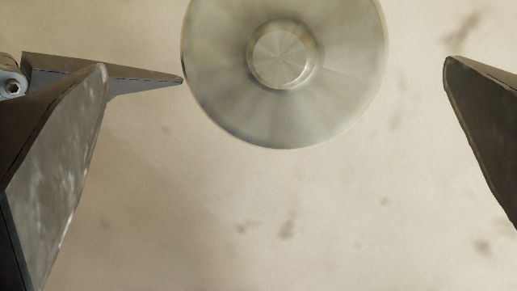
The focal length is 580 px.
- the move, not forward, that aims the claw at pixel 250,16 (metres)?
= left: 0.006; up: 0.004
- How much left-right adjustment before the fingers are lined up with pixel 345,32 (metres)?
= right: 0.019
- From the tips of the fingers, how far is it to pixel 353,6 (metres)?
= 0.031
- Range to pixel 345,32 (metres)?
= 0.154
